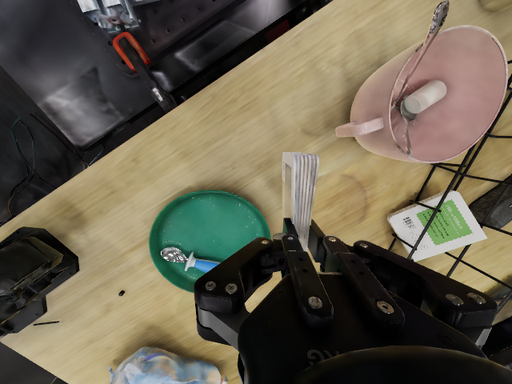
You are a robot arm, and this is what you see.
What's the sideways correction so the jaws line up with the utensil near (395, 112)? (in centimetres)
14.5 cm to the right
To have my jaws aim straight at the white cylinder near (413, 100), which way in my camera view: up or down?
up
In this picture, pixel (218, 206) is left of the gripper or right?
left
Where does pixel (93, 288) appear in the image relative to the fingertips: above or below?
below
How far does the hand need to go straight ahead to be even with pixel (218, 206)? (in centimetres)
around 10.1 cm
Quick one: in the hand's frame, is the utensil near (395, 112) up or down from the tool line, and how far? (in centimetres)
12.1 cm up
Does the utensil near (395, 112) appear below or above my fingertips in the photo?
above
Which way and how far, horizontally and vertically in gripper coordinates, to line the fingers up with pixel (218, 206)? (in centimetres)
10.5 cm to the left; 1.4 cm down
